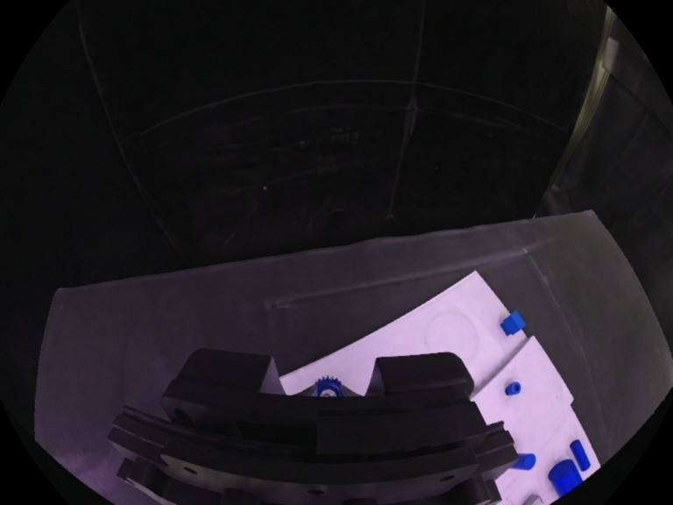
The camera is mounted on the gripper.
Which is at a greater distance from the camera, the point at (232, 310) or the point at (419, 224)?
point at (419, 224)
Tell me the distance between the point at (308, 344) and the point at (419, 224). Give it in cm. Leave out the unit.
94.3
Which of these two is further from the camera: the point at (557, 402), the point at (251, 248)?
point at (251, 248)
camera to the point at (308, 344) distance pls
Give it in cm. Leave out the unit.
23.8
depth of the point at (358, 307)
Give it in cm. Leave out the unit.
26.6
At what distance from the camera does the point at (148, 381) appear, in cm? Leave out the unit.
19.5
